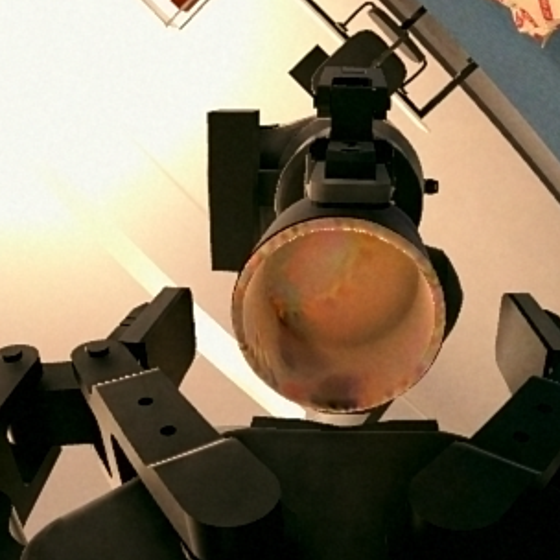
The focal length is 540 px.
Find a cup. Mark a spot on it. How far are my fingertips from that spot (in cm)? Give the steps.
Where the fingertips would meet: at (346, 315), depth ≈ 15.2 cm
Cup: at (299, 303), depth ≈ 17.9 cm
Forward = object depth − fingertip depth = 17.9 − 15.2 = 2.7 cm
Right of the fingertips ≈ -1.5 cm
Down from the fingertips ≈ 0.1 cm
Distance = √(forward² + right² + down²) = √(2.7² + (-1.5)² + 0.1²) = 3.1 cm
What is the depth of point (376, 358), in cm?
16.7
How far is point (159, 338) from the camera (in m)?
0.12
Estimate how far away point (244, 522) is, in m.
0.05
